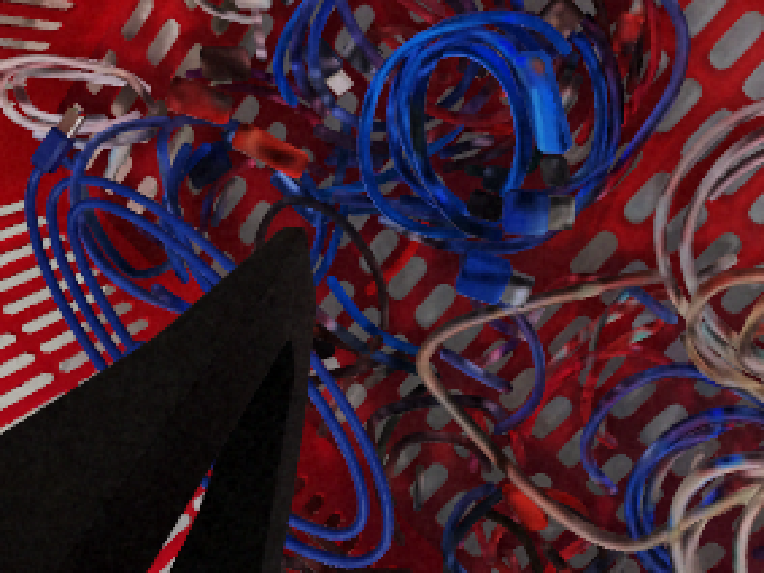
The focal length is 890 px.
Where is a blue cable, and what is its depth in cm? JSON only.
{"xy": [543, 98], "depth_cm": 23.4}
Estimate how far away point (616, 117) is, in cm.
28.0
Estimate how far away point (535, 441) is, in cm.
32.2
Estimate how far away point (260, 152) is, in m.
0.284
